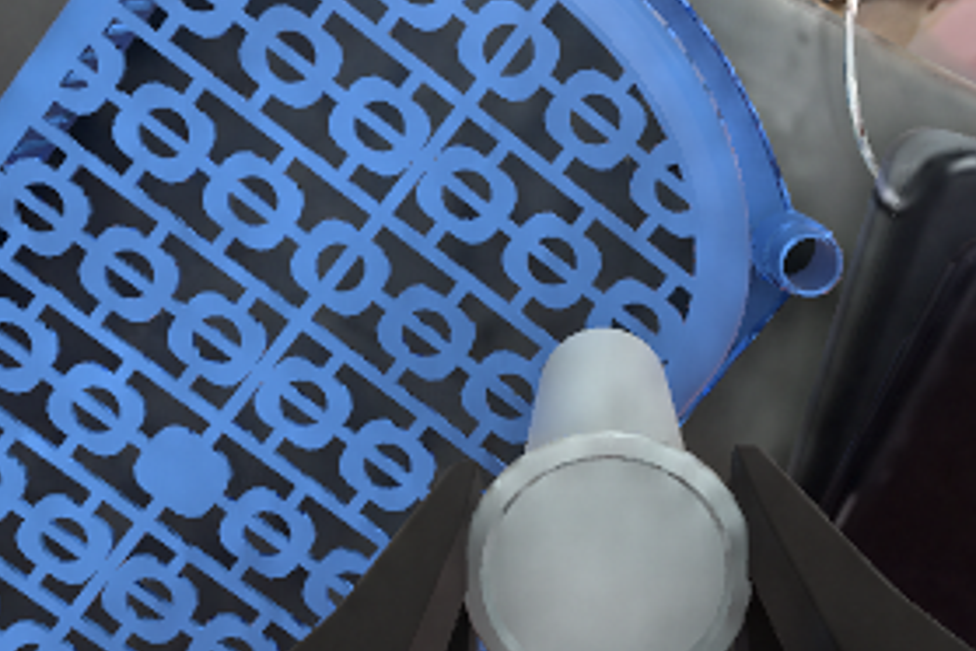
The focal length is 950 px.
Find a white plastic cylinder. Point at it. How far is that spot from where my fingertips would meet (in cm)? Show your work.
Where the fingertips would meet: pixel (604, 494), depth ≈ 11.4 cm
White plastic cylinder: pixel (599, 586), depth ≈ 10.1 cm
Forward = object depth - fingertip depth = 10.1 - 11.4 = -1.3 cm
Right of the fingertips ≈ -0.1 cm
Down from the fingertips ≈ 0.6 cm
Total distance = sqrt(forward^2 + right^2 + down^2) = sqrt((-1.3)^2 + (-0.1)^2 + 0.6^2) = 1.4 cm
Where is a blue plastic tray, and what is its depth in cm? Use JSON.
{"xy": [648, 22], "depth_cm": 21.8}
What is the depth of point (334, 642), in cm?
7.3
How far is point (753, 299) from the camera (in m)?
0.283
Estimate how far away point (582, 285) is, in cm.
22.3
